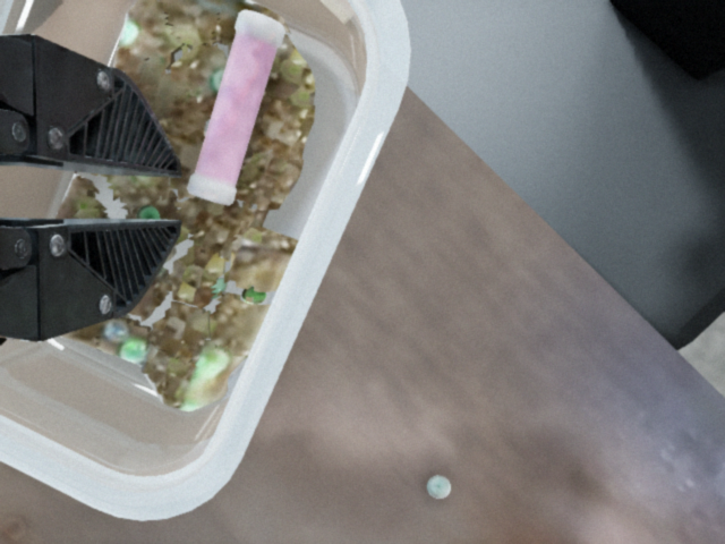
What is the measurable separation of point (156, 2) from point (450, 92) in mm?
563

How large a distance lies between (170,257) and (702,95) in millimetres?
684

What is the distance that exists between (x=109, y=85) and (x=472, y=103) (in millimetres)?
613

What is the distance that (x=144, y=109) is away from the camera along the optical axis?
0.165 metres

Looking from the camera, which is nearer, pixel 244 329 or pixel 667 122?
pixel 244 329

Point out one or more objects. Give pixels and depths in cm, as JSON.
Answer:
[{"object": "small pink thread spool", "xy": [240, 77], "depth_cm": 17.5}]

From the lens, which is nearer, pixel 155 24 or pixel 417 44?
pixel 155 24

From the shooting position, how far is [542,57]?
69.7 centimetres

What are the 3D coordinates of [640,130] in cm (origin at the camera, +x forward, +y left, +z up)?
(69.2, -31.7, 16.1)

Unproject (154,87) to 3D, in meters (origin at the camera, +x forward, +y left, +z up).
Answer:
(0.193, 0.066, 0.058)

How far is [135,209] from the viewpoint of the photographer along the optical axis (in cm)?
19.7

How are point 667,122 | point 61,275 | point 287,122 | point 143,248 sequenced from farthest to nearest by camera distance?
1. point 667,122
2. point 287,122
3. point 143,248
4. point 61,275

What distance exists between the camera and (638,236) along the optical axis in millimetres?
703

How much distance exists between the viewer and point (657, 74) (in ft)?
2.245

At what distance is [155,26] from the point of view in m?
0.190

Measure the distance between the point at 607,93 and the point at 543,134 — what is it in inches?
3.28

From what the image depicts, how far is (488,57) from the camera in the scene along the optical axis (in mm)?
703

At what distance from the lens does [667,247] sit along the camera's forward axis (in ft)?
2.299
